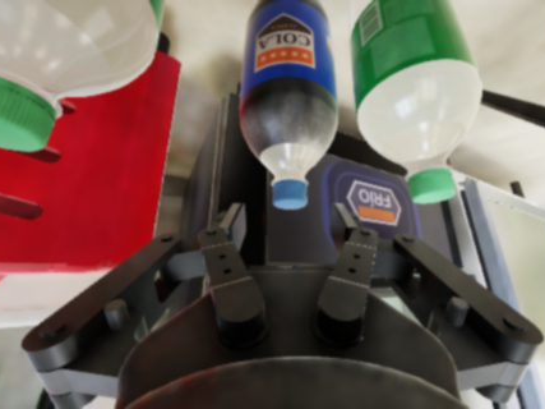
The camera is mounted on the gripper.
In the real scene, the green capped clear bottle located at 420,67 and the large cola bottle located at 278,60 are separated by 10.5 cm, point to point.
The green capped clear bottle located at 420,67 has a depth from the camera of 15.2 cm.
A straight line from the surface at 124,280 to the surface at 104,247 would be 19.7 cm long.
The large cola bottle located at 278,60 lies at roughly 19.2 cm from the camera.
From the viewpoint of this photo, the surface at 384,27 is 17.6 cm away.
